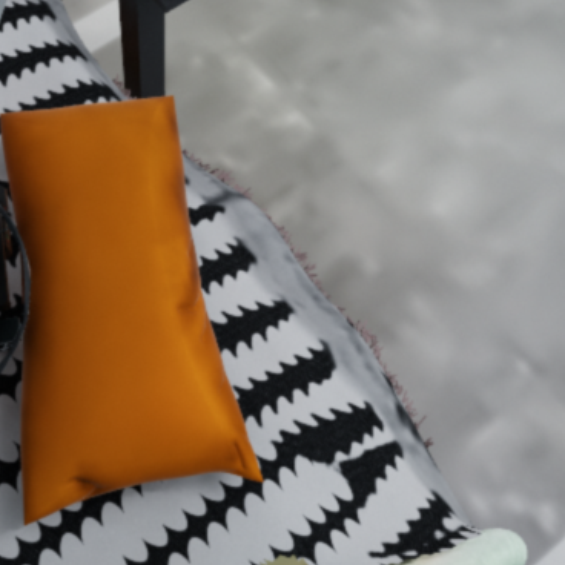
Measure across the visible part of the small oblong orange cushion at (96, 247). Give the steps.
Real span ≈ 34.9 cm
Endpoints: (71, 106), (140, 483)
Apparent span = √((140 - 71)² + (483 - 106)²) = 383 px
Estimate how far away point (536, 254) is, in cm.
138.0
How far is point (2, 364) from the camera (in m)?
0.71
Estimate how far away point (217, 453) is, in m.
0.78
